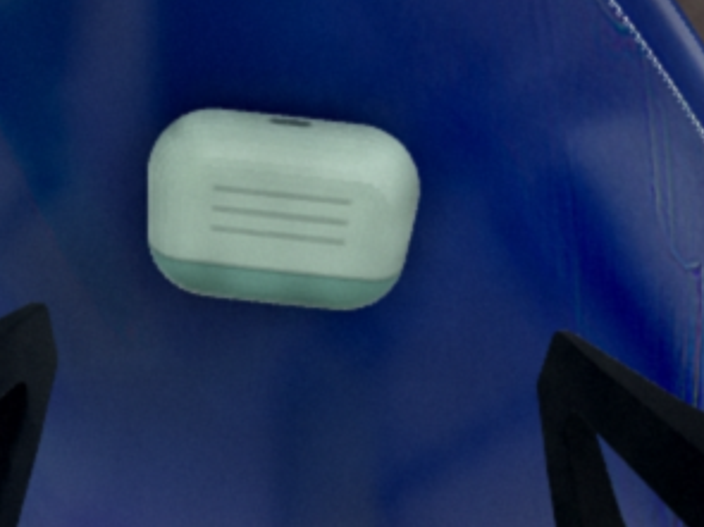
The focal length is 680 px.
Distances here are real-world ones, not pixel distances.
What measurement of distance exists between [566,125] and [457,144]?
1.08 inches

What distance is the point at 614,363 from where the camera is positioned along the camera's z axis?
101 mm

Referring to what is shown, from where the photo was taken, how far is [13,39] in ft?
0.447

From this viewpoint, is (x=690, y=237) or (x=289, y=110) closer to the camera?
(x=289, y=110)

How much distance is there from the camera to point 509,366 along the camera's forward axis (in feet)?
0.653

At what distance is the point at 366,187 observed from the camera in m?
0.140

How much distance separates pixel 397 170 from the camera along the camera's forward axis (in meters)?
0.141

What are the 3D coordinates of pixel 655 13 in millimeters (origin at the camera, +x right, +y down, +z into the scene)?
(72, -56, 140)

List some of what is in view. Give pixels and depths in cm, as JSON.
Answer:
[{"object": "pale green earbud case", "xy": [270, 175], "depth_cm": 13.7}]

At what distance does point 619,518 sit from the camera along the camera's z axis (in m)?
0.102

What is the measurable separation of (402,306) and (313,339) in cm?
2.7

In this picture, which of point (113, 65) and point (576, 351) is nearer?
point (576, 351)

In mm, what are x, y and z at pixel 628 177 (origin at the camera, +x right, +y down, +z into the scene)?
(71, -20, 164)

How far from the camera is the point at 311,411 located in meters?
0.206

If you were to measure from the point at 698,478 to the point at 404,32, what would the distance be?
0.107m

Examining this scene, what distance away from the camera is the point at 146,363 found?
19.4cm

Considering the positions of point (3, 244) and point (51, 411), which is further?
point (51, 411)

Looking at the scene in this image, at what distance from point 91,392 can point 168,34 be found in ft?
0.388
